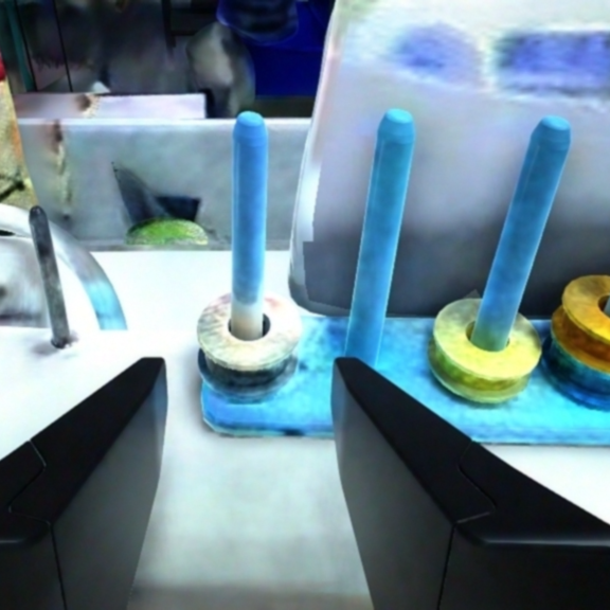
How far is the bobbin at pixel column 263, row 370 displaced sideways from the gripper fingers in millimeters? Answer: Right 3 millimetres
How far should the fingers shift up or down, in the wrist frame, to be in line with the dark blue bobbin at pixel column 600, row 394 in millimeters? Answer: Down 12 millimetres
The gripper tips — how far from the yellow bobbin at pixel column 522, row 347 in millimeters? Answer: 61 millimetres
